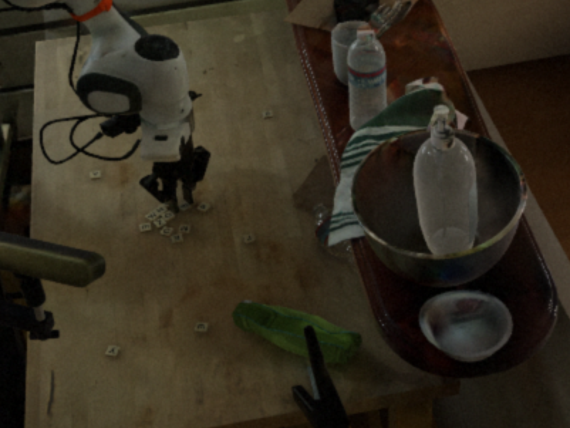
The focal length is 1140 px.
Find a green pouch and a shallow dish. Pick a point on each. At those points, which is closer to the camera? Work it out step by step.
Green pouch: pixel (289, 327), depth ≈ 182.9 cm
Shallow dish: pixel (464, 324), depth ≈ 162.2 cm
Depths: 162.2 < 182.9
Closer to the camera: shallow dish
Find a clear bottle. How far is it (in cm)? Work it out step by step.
Location: (454, 169)
Opposite edges: (416, 197), (477, 193)
Span in the image = √((477 − 416)² + (197 − 193)²) = 61 px
Real span ≈ 8.8 cm
Distance from the camera = focal length × real span ÷ span in the image = 1140 × 8.8 ÷ 61 = 164.5 cm
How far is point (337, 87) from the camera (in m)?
2.06
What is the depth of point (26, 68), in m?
3.04
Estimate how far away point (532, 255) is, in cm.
172.8
